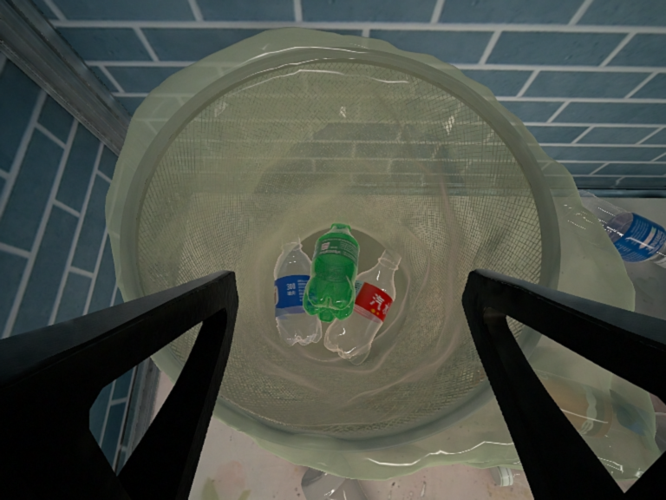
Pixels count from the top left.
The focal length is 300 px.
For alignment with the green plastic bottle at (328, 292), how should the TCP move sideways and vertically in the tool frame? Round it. 1 centimeter left / 15 centimeters down
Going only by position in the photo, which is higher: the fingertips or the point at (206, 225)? The point at (206, 225)
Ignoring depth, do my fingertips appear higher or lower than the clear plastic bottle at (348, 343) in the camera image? Higher
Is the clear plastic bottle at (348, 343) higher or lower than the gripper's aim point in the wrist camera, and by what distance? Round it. 21 centimeters down
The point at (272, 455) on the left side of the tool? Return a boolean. True
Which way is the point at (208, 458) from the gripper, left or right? Left
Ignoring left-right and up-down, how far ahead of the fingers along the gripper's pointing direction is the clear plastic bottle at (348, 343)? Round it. 18 centimeters
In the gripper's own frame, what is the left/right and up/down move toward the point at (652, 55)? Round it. 31 centimeters right / 9 centimeters up
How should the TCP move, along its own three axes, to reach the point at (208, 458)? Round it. 17 centimeters left / 36 centimeters down / 13 centimeters forward
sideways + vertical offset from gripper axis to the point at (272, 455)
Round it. 8 centimeters left / 35 centimeters down
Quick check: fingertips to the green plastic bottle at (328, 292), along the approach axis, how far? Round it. 20 centimeters
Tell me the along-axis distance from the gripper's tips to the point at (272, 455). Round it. 13 centimeters
